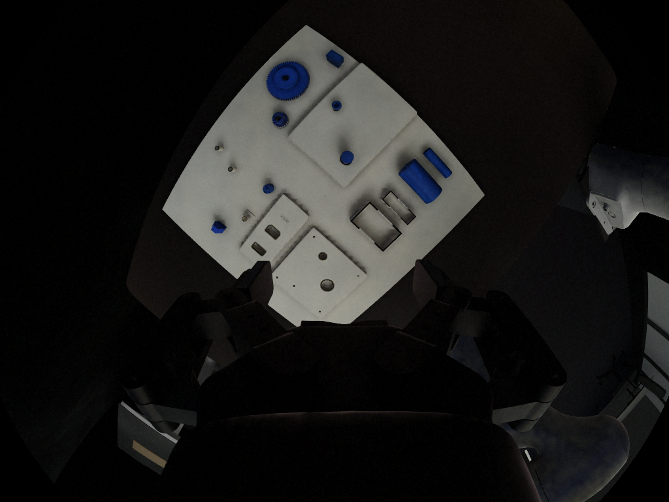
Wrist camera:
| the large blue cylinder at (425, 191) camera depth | 31.7 cm. |
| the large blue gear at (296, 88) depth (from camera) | 29.6 cm. |
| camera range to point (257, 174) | 34.7 cm. |
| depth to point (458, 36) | 26.4 cm. |
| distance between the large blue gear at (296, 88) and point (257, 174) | 13.9 cm. |
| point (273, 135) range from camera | 32.8 cm. |
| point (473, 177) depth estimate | 34.2 cm. |
